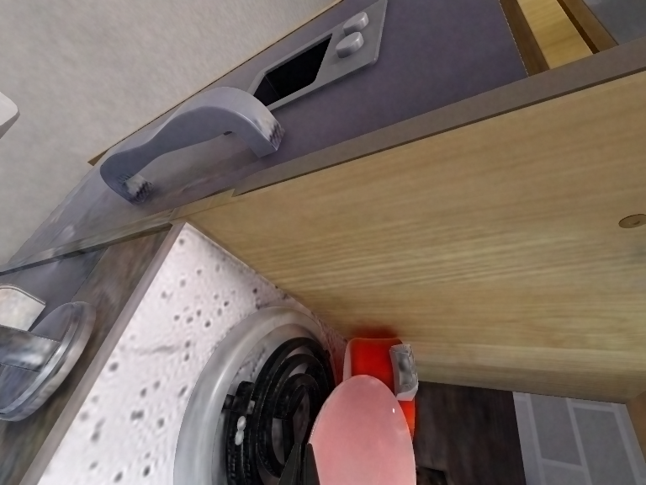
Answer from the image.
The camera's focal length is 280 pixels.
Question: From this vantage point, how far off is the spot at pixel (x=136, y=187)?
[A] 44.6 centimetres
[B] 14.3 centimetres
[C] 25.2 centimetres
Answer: C

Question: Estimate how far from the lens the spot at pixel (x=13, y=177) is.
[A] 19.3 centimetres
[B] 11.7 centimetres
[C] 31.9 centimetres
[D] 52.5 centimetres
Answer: D

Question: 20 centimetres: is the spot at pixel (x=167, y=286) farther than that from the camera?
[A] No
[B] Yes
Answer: A

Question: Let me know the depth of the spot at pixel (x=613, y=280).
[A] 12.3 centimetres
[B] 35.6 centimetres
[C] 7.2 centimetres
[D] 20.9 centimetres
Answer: A

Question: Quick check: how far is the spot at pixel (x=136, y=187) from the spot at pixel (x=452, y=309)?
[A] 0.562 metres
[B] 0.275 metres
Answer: B

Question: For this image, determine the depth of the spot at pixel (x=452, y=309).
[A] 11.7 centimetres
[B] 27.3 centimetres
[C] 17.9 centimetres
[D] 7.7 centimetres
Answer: C

